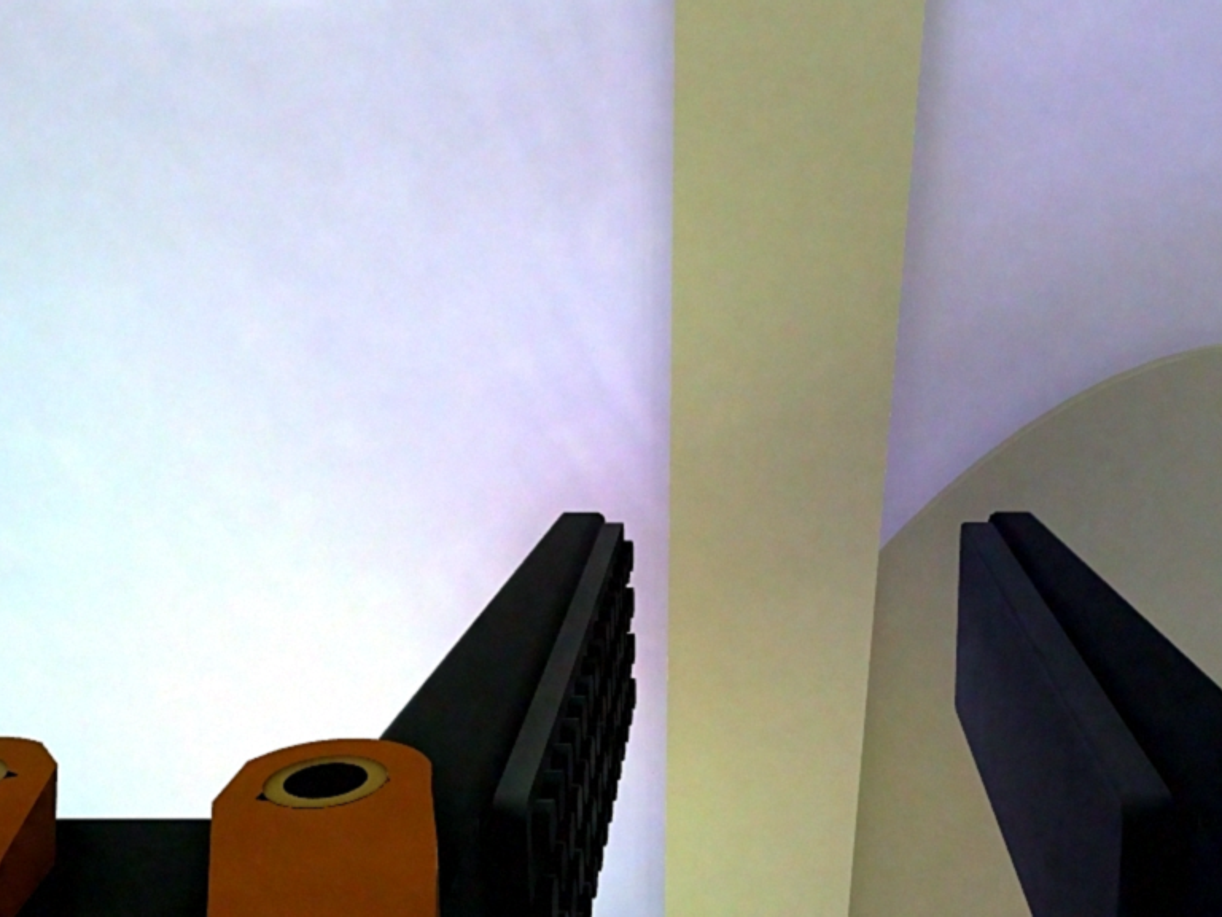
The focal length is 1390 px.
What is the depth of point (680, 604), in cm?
16.8
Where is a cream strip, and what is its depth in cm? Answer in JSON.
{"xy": [823, 346], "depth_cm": 15.3}
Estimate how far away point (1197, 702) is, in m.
0.09
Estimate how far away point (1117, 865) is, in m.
0.08
